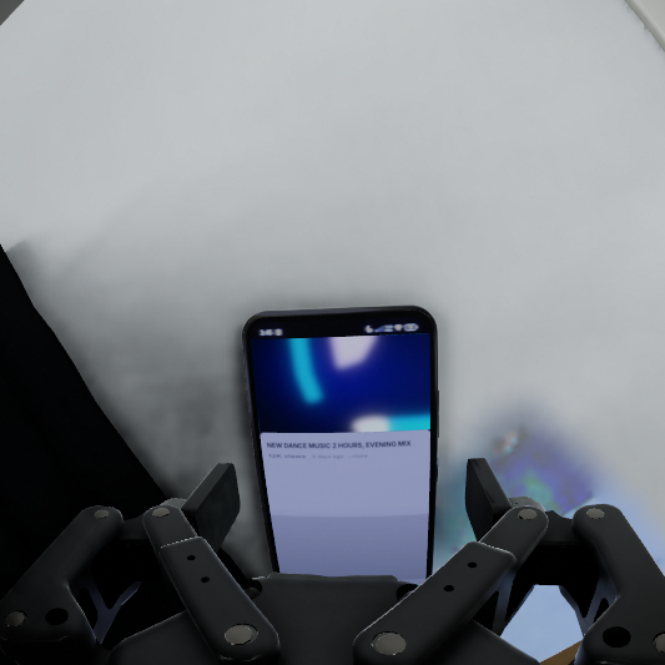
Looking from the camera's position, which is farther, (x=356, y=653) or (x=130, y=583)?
(x=130, y=583)

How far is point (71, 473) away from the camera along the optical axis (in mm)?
151

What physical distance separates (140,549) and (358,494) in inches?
3.76

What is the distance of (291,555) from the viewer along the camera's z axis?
0.584ft

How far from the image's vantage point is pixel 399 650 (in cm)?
5.5

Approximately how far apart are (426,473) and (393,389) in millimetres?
40

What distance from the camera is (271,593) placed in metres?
0.08

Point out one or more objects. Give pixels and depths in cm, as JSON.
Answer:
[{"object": "black smartphone", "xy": [372, 487], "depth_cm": 16.8}, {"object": "black fabric", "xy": [29, 337], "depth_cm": 15.9}]

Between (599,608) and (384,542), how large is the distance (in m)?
0.11

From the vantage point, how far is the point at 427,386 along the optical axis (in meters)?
0.16

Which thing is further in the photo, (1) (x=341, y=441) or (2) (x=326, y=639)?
(1) (x=341, y=441)

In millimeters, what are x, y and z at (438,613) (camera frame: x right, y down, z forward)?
(19, 52, 63)

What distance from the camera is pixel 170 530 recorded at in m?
0.10

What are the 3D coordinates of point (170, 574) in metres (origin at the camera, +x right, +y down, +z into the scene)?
(-0.036, 0.054, 0.077)

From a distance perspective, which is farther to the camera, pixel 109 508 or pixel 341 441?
pixel 341 441

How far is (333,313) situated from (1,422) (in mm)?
143

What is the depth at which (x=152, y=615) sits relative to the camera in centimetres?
14.0

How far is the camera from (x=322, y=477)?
0.557ft
